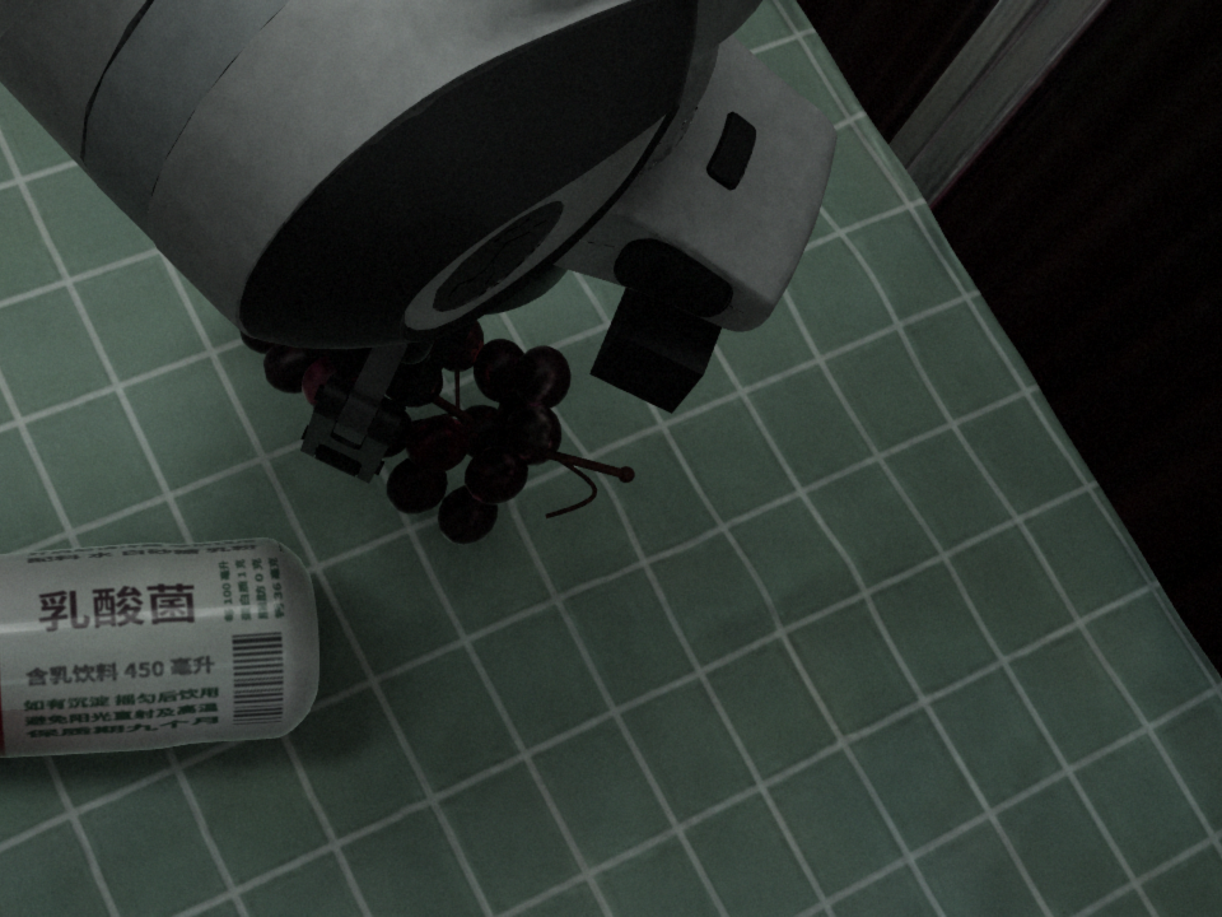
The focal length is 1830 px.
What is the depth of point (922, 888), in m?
0.681
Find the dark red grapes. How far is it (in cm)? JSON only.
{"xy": [423, 480], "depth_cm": 61.8}
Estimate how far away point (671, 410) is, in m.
0.497
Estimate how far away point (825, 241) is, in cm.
78.0
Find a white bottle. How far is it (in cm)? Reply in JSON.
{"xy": [92, 660], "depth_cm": 58.5}
